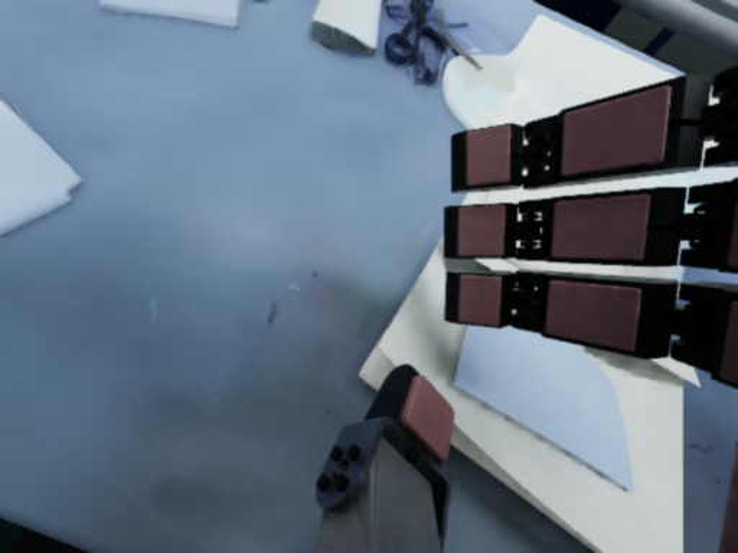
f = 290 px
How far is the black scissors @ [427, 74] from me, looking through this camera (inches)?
Estimated at 12.0 inches.
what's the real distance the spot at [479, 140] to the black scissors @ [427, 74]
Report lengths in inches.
About 9.2 inches, straight-line.
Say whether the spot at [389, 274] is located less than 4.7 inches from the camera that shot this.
No.
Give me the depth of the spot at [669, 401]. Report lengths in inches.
It's 7.6 inches away.
